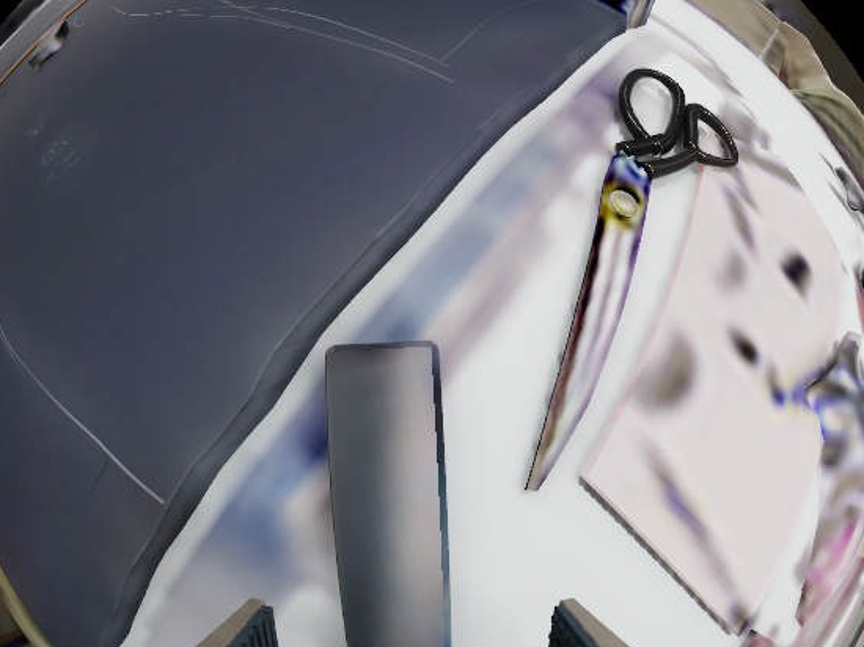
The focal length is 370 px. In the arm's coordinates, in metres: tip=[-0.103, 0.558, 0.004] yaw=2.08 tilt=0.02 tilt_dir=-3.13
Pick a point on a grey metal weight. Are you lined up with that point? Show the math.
Grey metal weight: at (382, 388)
Going straight down, the gripper lands at: (411, 586)
Error right in the picture ≈ -0.010 m
Error up in the picture ≈ 0.072 m
Picture right, in the arm's axes = (cos(yaw), sin(yaw)) = (cos(2.08), sin(2.08)) = (-0.487, 0.873)
Picture up, in the arm's axes = (-sin(yaw), cos(yaw)) = (-0.873, -0.487)
Move = error right · picture right + error up · picture up = -0.010 · (-0.487, 0.873) + 0.072 · (-0.873, -0.487) = (-0.058, -0.044) m
Target = tip + move = (-0.103, 0.558) + (-0.058, -0.044) = (-0.161, 0.514) m
Distance to move = √((-0.058)² + (-0.044)²) = 0.073 m
Lined up (within 0.02 m)? 0.073 ≥ 0.02, so no
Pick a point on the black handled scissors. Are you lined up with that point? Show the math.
Black handled scissors: at (622, 179)
Going straight down, the gripper lands at: (411, 586)
Error right in the picture ≈ 0.117 m
Error up in the picture ≈ 0.188 m
Picture right, in the arm's axes = (cos(yaw), sin(yaw)) = (cos(2.08), sin(2.08)) = (-0.487, 0.873)
Picture up, in the arm's axes = (-sin(yaw), cos(yaw)) = (-0.873, -0.487)
Move = error right · picture right + error up · picture up = 0.117 · (-0.487, 0.873) + 0.188 · (-0.873, -0.487) = (-0.221, 0.011) m
Target = tip + move = (-0.103, 0.558) + (-0.221, 0.011) = (-0.324, 0.569) m
Distance to move = √((-0.221)² + 0.011²) = 0.221 m
Lined up (within 0.02 m)? 0.221 ≥ 0.02, so no
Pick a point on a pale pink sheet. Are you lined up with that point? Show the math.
Pale pink sheet: at (718, 476)
Going straight down, the gripper lands at: (411, 586)
Error right in the picture ≈ 0.162 m
Error up in the picture ≈ 0.024 m
Picture right, in the arm's axes = (cos(yaw), sin(yaw)) = (cos(2.08), sin(2.08)) = (-0.487, 0.873)
Picture up, in the arm's axes = (-sin(yaw), cos(yaw)) = (-0.873, -0.487)
Move = error right · picture right + error up · picture up = 0.162 · (-0.487, 0.873) + 0.024 · (-0.873, -0.487) = (-0.100, 0.130) m
Target = tip + move = (-0.103, 0.558) + (-0.100, 0.130) = (-0.203, 0.688) m
Distance to move = √((-0.100)² + 0.130²) = 0.164 m
Lined up (within 0.02 m)? 0.164 ≥ 0.02, so no
